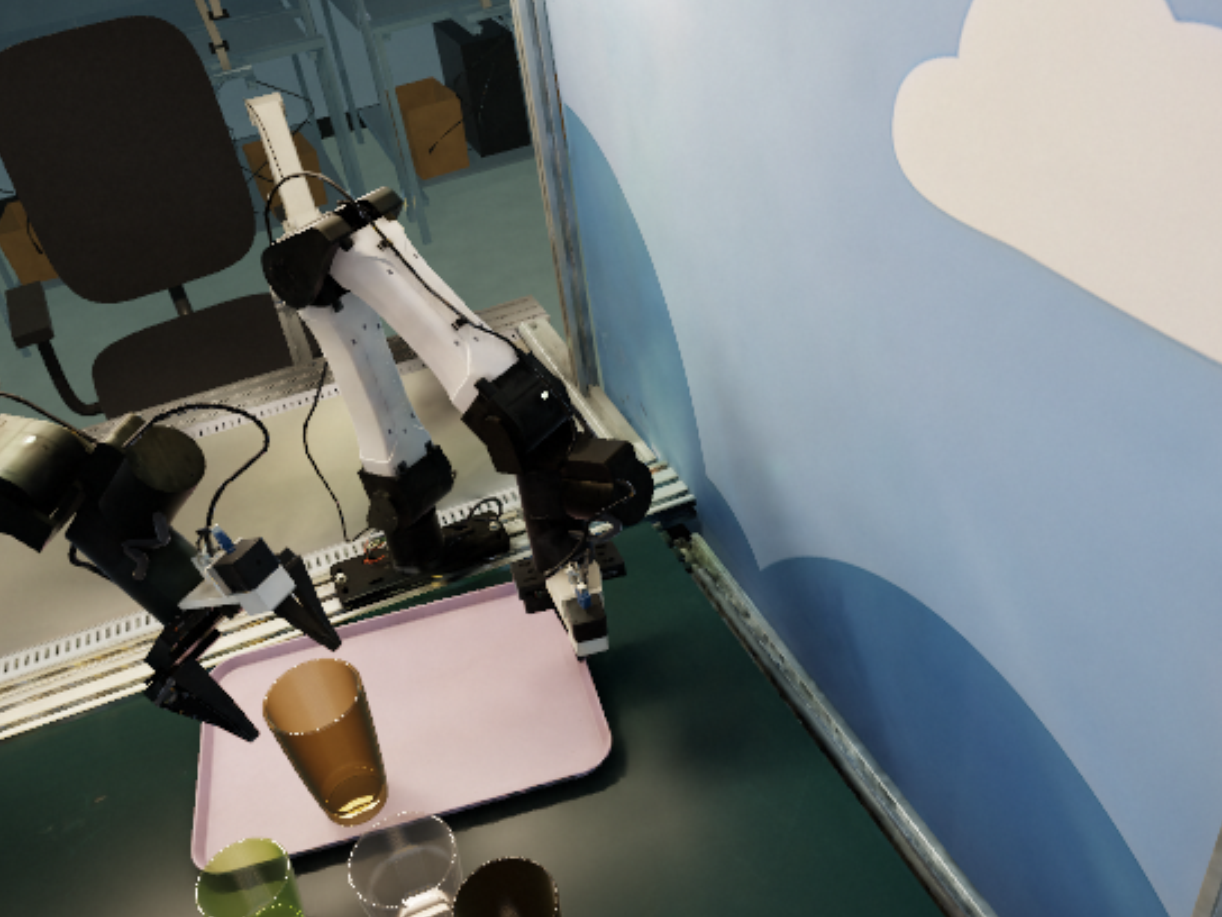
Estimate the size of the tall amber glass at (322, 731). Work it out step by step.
Actual span ≈ 15.3 cm
Opposite edges: (300, 663), (354, 825)
Span in pixels = sqrt((354 - 300)^2 + (825 - 663)^2) = 171 px
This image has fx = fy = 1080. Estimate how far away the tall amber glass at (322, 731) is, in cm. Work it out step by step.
Distance = focal length * actual span / span in pixels = 1080 * 15.3 / 171 = 96.6 cm
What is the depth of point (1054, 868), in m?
0.746
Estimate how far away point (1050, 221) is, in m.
0.544
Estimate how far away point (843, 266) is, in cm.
75.6
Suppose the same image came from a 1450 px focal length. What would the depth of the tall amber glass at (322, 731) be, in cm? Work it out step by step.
Distance = focal length * actual span / span in pixels = 1450 * 15.3 / 171 = 129.7 cm
